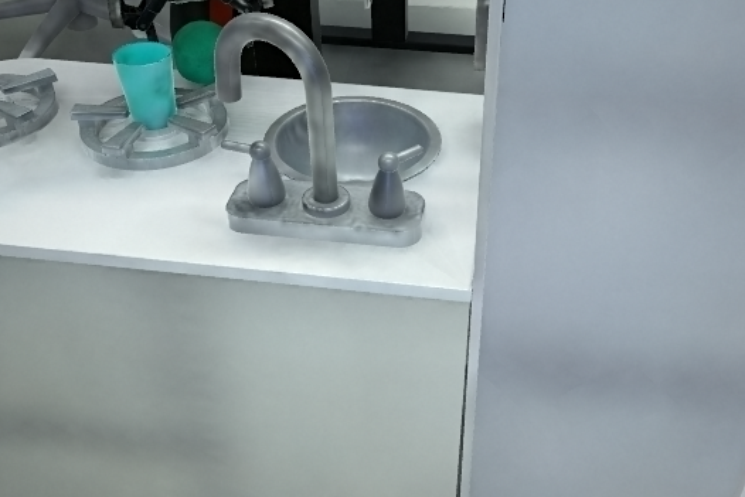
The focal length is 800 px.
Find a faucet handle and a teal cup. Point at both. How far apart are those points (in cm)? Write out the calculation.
Faucet handle: pixel (380, 200), depth ≈ 62.6 cm
Teal cup: pixel (153, 95), depth ≈ 71.0 cm
Gap in the image plane ≈ 22.8 cm
Depth gap = 71.0 - 62.6 = 8.4 cm
Straight-line distance = √(gap in the image plane² + depth gap²) = √(22.8² + 8.4²) = 24.3 cm
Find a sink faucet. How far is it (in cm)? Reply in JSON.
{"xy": [227, 78], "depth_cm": 60.9}
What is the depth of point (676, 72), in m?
0.489
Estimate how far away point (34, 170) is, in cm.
69.5
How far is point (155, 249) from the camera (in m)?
0.616
